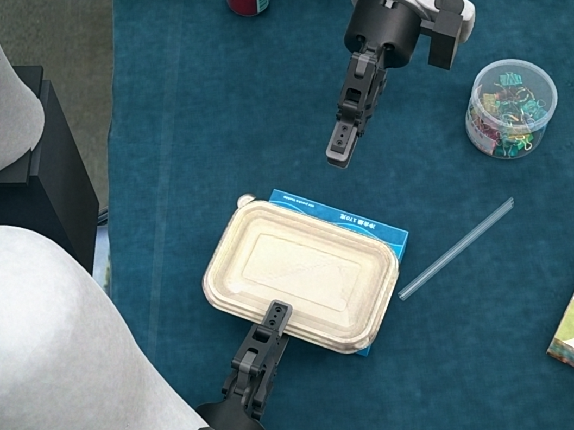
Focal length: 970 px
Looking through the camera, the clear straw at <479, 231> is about 43.7 inches away.
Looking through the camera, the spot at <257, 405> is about 34.8 inches away.
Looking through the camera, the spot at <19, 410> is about 17.0 inches away.
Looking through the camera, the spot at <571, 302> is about 40.4 inches away.
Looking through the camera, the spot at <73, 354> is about 17.3 inches away.
